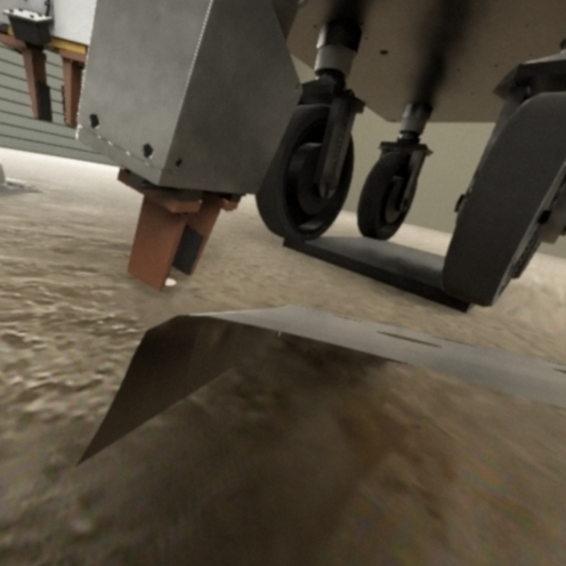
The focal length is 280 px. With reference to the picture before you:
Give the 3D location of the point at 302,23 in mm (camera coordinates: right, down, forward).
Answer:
(21, -326, 391)

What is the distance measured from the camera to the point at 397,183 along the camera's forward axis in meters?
0.64

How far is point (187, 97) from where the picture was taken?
0.11m

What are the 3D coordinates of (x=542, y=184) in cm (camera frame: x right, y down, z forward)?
(17.6, -6.5, 22.0)

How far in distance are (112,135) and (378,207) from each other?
56.6cm

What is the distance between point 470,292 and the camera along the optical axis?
0.921 feet

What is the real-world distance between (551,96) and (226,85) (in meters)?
0.26

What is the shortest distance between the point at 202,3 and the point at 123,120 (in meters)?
0.05

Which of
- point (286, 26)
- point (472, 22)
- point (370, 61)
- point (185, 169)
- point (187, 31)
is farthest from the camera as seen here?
point (370, 61)

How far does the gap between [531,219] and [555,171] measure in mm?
32

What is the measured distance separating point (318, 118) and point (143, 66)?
0.33 m

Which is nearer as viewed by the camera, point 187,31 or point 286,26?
point 187,31

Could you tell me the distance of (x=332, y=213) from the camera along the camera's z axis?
1.631 ft

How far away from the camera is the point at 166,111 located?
107 mm

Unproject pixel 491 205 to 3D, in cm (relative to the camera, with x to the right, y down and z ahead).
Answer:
(15.4, -5.5, 23.6)

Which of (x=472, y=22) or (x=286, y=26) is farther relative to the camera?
(x=472, y=22)

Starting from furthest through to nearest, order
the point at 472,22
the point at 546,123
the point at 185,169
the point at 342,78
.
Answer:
1. the point at 342,78
2. the point at 472,22
3. the point at 546,123
4. the point at 185,169

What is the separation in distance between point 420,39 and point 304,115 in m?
0.17

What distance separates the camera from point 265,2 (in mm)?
125

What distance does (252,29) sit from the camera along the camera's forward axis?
0.412 feet

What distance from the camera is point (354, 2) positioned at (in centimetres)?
33.8

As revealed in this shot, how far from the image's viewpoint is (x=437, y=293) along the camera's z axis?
1.106 ft
